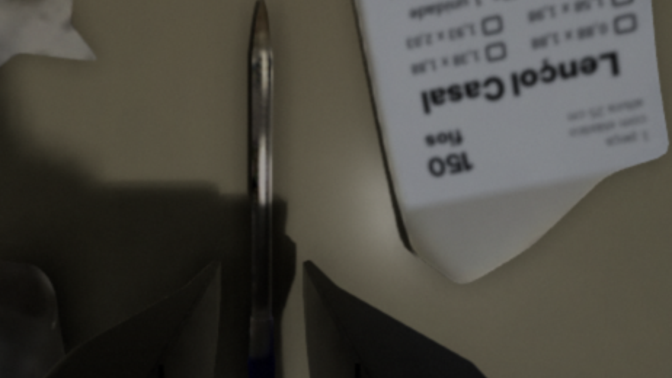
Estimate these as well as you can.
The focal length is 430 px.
Input: How much distance separates the camera from the white paper label at pixel (x=560, y=41), in millimetres?
Output: 162
Input: Could you estimate how far the ballpoint pen at pixel (x=258, y=138) is from the camera, in millimetres?
Output: 144
Input: Compute the depth of the spot at (x=568, y=192) in camera coordinates. (in millimetres)
Output: 169
Input: depth from camera for the spot at (x=98, y=358)
(in millimetres)
Output: 74
Input: So how far away from us is the spot at (x=472, y=74) in this picture, in millimetres?
Output: 159
Input: What's the length of the vector from the white paper label at pixel (x=560, y=41) to the spot at (x=53, y=371), in millimetres?
Output: 176
